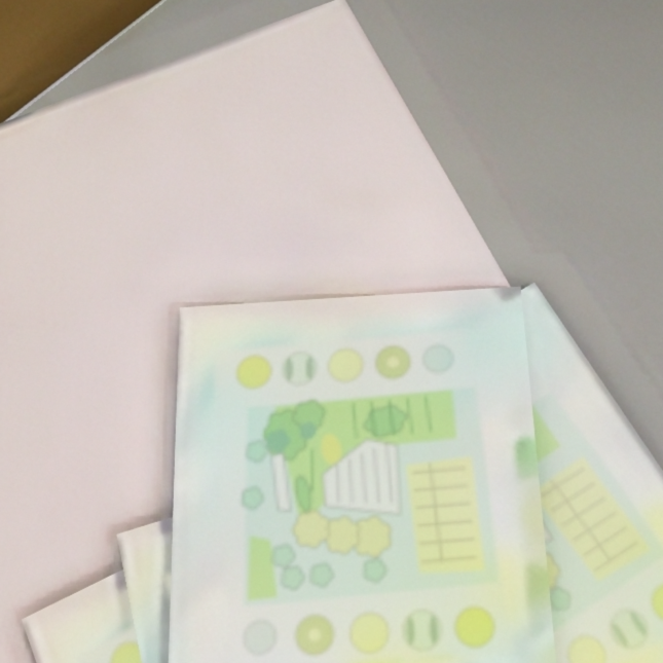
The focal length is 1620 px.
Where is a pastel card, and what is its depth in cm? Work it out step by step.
Position in the image: (391, 501)
Edges: (172, 539), (541, 509)
Apparent span = √((541 − 172)² + (539 − 509)²) = 370 px
True span ≈ 7.0 cm
Distance = focal length × true span / apparent span = 1620 × 7.0 / 370 = 30.6 cm
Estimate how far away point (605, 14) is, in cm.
36.9
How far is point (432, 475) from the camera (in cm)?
31.1
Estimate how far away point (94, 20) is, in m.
0.39
